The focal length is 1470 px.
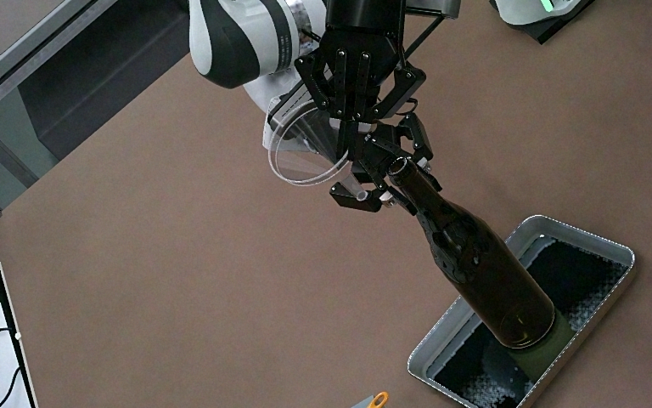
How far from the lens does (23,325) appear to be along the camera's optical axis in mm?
2496

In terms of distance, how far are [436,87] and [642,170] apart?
47.5 centimetres

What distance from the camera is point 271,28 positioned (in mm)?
1730

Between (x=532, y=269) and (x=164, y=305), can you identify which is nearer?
(x=532, y=269)

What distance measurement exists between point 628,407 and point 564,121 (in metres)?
0.521

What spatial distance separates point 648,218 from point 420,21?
2.398 feet

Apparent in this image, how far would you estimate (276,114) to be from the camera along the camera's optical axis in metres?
1.692

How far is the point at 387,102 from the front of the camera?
138.3cm

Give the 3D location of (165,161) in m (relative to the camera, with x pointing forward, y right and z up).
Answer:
(2.585, -0.281, 0.074)

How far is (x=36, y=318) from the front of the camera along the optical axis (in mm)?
2486

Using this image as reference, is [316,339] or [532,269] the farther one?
[316,339]

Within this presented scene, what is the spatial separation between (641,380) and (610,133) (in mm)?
422

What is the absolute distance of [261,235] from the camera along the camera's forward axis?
2250 millimetres

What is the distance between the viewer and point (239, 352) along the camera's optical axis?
2083 millimetres

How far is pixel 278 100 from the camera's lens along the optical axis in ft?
5.650

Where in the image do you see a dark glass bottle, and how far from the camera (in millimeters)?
(508, 284), 1691 millimeters

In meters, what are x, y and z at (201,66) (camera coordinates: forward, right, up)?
(1.737, -0.147, 0.162)

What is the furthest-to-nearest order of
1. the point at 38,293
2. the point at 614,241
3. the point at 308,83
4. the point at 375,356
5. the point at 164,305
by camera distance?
the point at 38,293
the point at 164,305
the point at 375,356
the point at 614,241
the point at 308,83
